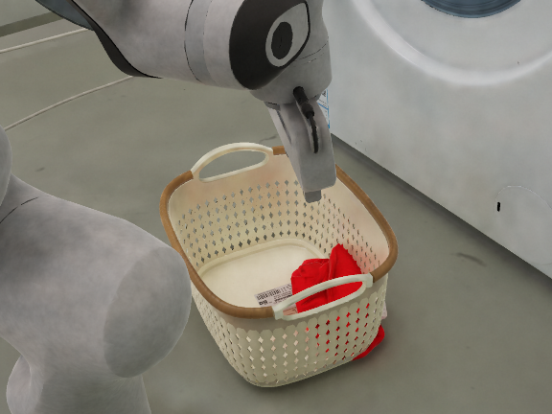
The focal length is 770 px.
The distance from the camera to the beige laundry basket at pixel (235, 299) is 100.5 centimeters.
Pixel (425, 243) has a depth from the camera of 108.3 centimeters.
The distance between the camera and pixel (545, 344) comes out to 92.1 centimeters.
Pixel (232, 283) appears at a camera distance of 103.1 centimeters.
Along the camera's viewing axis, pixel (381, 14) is 106.8 centimeters out.
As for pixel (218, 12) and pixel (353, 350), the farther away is pixel (353, 350).
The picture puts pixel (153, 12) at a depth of 66.3 centimeters.
